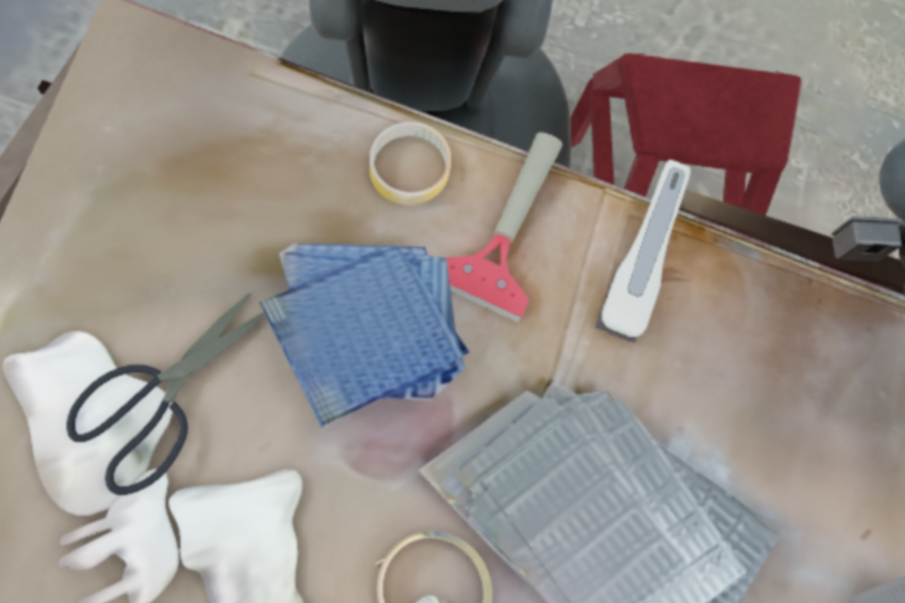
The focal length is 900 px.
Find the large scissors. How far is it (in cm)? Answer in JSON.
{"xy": [178, 376], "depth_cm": 84.3}
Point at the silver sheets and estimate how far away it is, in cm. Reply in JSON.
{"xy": [638, 550], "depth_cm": 77.9}
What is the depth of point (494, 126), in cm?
155.2
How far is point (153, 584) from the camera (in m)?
0.76
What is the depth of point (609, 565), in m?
0.77
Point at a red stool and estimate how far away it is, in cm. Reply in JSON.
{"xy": [716, 118], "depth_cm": 136.4}
